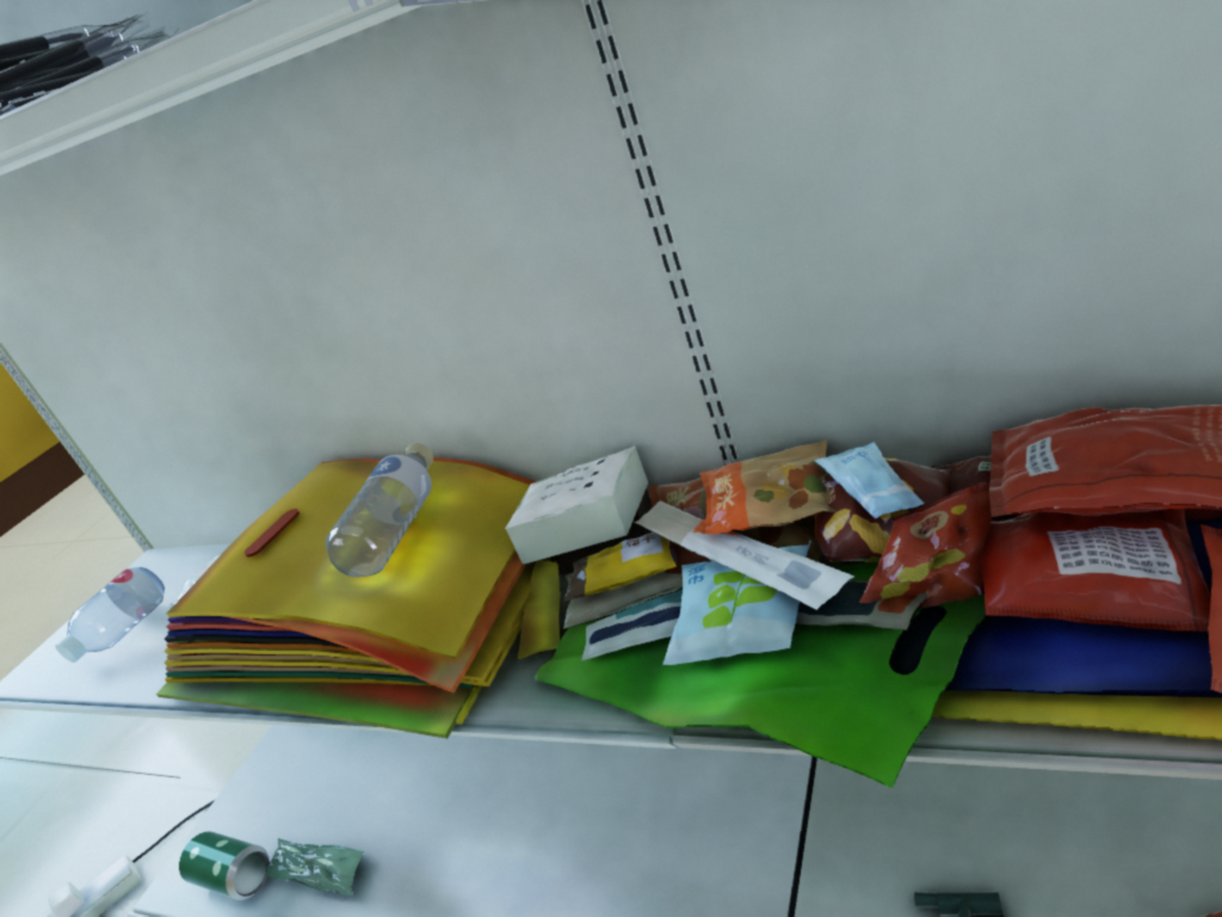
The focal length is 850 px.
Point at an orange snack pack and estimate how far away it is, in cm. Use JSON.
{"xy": [773, 492], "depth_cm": 72.9}
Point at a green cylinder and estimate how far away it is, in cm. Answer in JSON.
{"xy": [220, 872], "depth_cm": 109.2}
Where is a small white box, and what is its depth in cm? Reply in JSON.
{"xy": [602, 506], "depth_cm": 78.3}
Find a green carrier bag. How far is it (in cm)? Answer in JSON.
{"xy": [838, 718], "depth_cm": 56.4}
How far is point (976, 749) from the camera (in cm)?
55.1
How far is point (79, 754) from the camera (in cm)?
172.8
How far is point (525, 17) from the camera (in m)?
0.65
